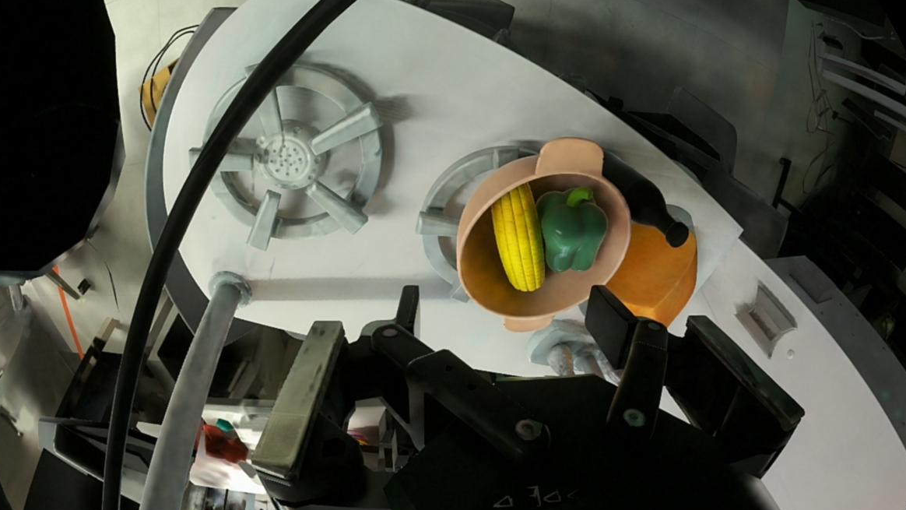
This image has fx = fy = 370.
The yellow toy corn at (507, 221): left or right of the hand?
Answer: right
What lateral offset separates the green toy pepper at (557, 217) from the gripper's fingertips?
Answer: right: 44 millimeters
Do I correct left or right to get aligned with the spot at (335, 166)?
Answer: left
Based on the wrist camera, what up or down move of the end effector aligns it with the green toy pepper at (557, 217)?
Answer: up: 23 millimeters
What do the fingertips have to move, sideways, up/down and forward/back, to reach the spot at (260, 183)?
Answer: left: 162 millimeters / up: 40 millimeters / forward: 102 millimeters
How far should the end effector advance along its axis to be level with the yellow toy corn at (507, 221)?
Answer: roughly 65 millimeters
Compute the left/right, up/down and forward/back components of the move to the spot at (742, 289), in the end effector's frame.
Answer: right: 337 millimeters / down: 64 millimeters / forward: 147 millimeters
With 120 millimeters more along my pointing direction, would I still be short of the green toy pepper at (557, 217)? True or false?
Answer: false
